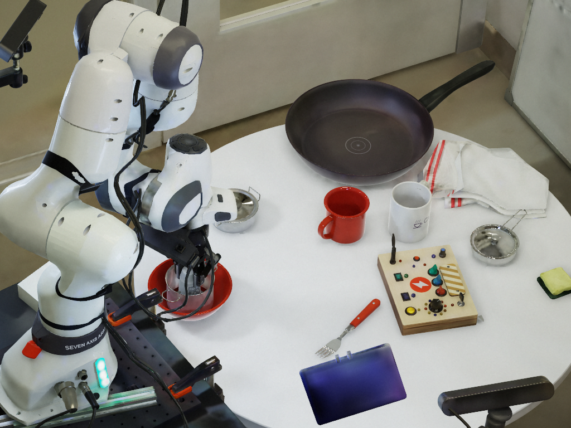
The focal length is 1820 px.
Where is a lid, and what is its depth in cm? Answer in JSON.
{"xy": [507, 241], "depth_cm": 362.7}
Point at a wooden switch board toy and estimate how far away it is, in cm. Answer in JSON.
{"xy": [439, 290], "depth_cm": 351.4}
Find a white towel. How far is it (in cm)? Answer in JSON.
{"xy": [471, 164], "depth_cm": 380.1}
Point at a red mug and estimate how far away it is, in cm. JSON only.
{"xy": [346, 207], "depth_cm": 368.3}
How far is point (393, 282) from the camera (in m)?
3.53
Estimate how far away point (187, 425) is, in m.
3.09
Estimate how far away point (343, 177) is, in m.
3.73
